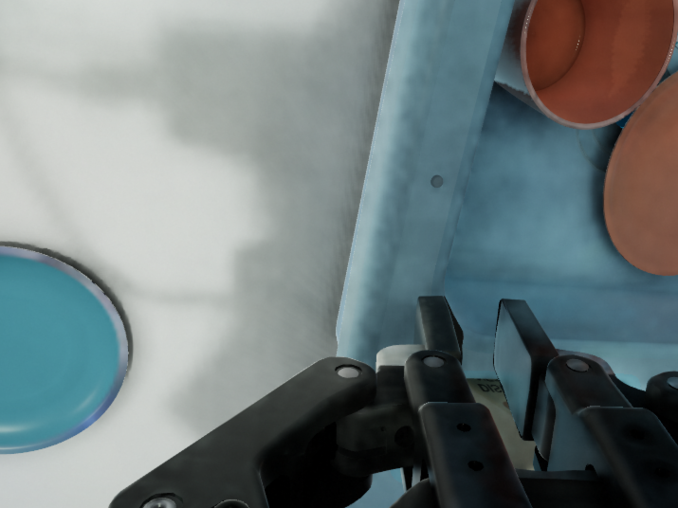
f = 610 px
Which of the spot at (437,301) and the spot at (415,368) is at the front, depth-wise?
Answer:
the spot at (415,368)
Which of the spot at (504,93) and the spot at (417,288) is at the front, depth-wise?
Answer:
the spot at (417,288)
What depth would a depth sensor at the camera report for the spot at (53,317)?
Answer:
about 0.265 metres
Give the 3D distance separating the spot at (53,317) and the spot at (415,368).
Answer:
about 0.200 metres
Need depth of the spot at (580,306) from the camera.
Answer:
about 0.254 metres
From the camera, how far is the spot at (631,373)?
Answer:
about 0.233 metres
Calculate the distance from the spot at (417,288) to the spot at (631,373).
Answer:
about 0.102 metres
